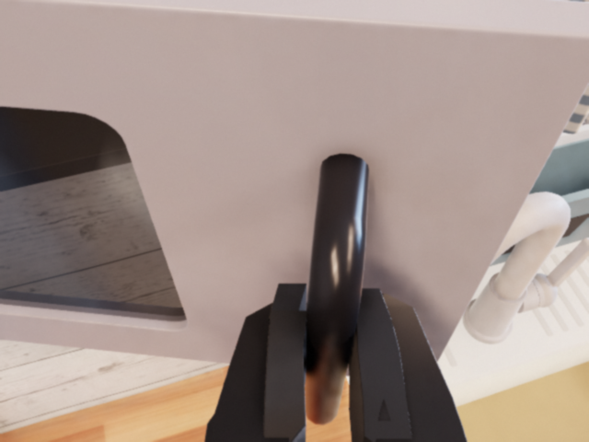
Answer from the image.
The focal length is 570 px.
Find which of the tap lever near (543, 287) and the point at (531, 253) lies farther from the camera.

The tap lever near (543, 287).

Between the point at (294, 209) and the point at (239, 122), what's closest to the camera?

The point at (239, 122).

Looking at this photo, what's the depth of the point at (140, 402)?

547 millimetres.

Estimate how far from the lens the point at (277, 65) is.

96 millimetres.

